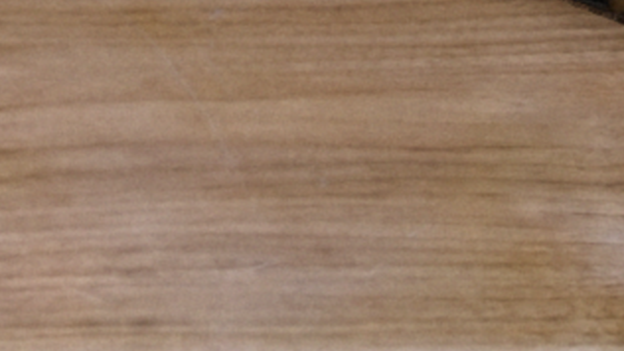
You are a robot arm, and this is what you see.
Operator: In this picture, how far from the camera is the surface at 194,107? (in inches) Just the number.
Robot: 16.1
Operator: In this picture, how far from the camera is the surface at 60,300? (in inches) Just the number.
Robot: 14.9
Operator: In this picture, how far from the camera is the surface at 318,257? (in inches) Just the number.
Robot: 15.4
